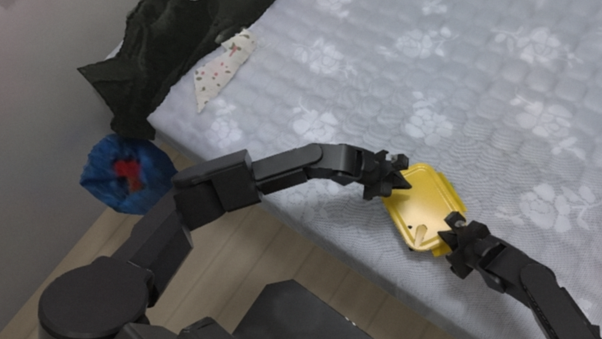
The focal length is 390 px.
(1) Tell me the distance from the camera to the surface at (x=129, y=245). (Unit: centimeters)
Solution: Approx. 61.2cm
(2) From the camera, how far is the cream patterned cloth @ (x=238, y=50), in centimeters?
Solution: Approx. 126.9cm
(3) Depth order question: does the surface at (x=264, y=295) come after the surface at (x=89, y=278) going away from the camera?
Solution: Yep
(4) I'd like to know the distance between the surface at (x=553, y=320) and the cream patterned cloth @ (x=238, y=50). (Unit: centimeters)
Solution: Approx. 109.5cm
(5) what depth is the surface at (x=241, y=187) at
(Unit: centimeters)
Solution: Approx. 79.0cm
